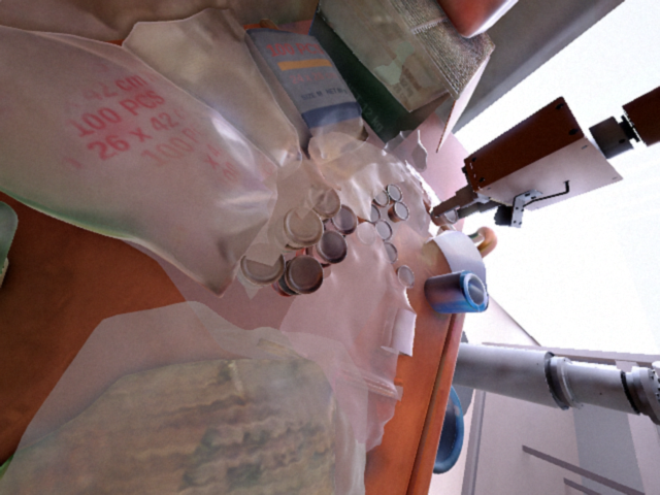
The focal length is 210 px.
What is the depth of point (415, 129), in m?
0.412
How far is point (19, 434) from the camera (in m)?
0.150
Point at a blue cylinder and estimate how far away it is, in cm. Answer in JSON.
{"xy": [450, 294], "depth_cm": 35.0}
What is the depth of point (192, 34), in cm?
29.4
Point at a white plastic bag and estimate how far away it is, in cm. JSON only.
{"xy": [158, 140], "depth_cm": 16.5}
